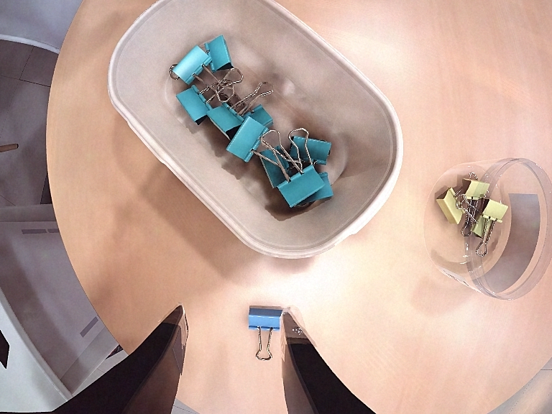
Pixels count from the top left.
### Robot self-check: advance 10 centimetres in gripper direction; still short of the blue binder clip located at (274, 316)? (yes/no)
No.

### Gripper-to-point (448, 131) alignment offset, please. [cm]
right: 16.8; up: 6.2

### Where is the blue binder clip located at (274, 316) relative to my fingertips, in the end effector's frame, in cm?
right: 1.9; down: 6.7; forward: 7.0

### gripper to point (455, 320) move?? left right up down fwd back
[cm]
right: 18.7; down: 9.7; forward: 6.4

